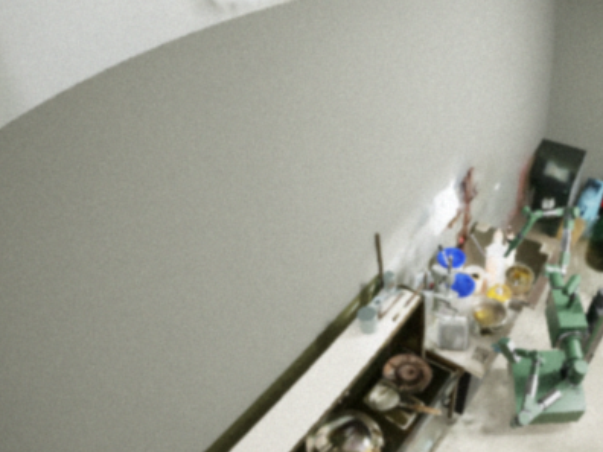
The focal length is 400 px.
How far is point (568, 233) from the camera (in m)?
2.284
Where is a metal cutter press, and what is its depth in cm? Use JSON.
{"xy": [448, 292], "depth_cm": 212.3}
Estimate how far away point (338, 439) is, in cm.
170.0
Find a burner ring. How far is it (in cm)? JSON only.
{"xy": [414, 358], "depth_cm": 216.9}
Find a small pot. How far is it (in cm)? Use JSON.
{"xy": [521, 286], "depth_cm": 246.7}
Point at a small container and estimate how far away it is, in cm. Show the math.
Pixel: (367, 324)
Opposite edges: (365, 306), (369, 334)
Size in pixels = √((369 - 365)² + (334 - 306)²) = 28 px
Real size ≈ 12.9 cm
Distance = focal length · real size / size in pixels = 400 · 12.9 / 28 = 184.3 cm
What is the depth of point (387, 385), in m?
1.994
